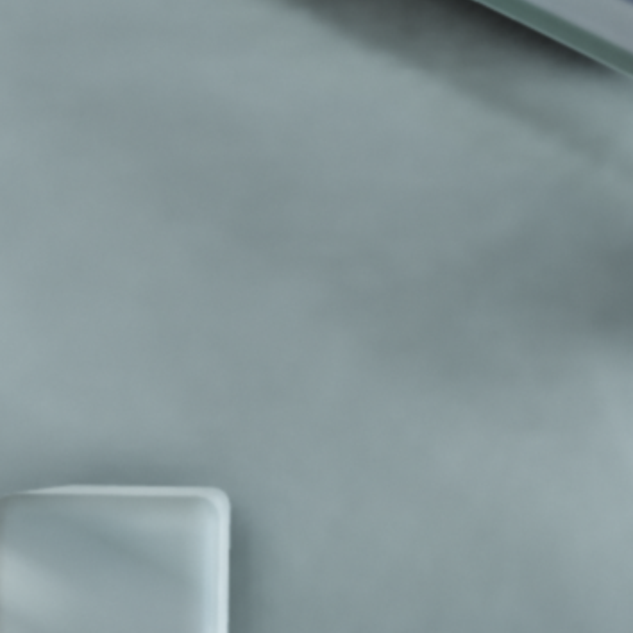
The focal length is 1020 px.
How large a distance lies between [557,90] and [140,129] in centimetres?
7.3

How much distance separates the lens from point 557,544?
17.3cm

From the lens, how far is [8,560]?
122mm

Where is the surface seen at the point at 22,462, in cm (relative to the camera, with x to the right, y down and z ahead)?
(-5.0, 2.5, 17.0)

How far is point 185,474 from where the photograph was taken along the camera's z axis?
17.1cm

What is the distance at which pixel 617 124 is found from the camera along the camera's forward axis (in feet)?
0.602

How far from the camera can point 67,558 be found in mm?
122

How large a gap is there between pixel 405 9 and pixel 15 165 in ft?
0.242

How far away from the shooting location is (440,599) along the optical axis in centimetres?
17.0

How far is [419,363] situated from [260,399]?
0.028m

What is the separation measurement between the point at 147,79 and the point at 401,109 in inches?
1.77

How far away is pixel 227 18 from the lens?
0.182 meters

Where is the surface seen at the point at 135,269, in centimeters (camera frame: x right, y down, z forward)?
(-3.1, -0.8, 17.5)

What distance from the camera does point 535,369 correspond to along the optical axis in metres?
0.177

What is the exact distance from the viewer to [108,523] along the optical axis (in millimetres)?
123

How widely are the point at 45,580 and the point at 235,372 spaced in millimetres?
60

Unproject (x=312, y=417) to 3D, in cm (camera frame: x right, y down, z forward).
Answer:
(-0.1, 1.7, 17.3)

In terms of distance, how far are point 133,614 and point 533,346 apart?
0.087m
